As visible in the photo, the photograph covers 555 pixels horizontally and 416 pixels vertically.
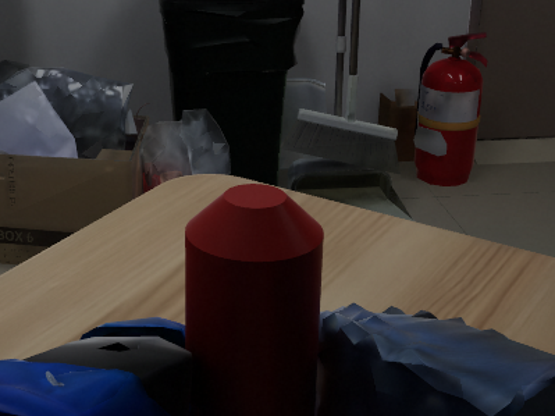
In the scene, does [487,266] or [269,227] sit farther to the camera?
[487,266]

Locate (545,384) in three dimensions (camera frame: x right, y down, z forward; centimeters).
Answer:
(1.3, 0.9, 5.2)

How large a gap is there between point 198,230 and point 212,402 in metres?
0.010

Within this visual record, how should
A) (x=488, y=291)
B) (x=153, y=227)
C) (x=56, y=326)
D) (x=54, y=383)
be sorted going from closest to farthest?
1. (x=54, y=383)
2. (x=56, y=326)
3. (x=488, y=291)
4. (x=153, y=227)

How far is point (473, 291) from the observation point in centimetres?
56.3

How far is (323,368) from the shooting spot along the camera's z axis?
0.065 m

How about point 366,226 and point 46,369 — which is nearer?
point 46,369

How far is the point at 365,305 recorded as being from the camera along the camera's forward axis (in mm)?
545

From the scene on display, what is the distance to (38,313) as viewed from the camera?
52.2cm

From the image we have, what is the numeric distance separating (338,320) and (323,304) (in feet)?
1.586

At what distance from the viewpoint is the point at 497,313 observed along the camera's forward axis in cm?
54.3

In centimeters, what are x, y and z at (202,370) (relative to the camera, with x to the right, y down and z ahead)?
(-0.4, 0.9, 6.0)

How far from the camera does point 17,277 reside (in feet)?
1.823

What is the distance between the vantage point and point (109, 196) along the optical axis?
2046 mm

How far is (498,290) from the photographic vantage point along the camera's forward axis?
56.6 centimetres

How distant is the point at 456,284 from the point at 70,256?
214 millimetres
